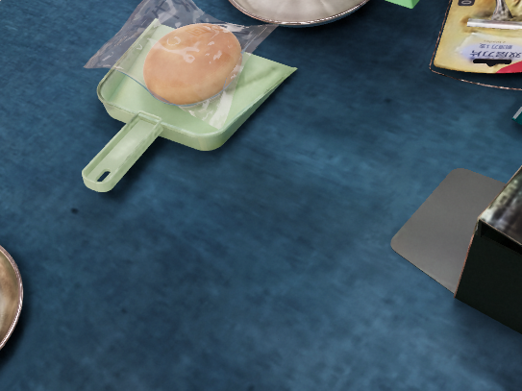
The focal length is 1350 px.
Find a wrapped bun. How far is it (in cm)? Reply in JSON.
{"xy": [200, 60], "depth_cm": 100.4}
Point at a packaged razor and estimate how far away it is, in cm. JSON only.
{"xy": [479, 41], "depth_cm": 101.6}
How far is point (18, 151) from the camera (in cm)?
102.5
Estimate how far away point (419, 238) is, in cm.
91.1
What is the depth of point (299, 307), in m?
0.890
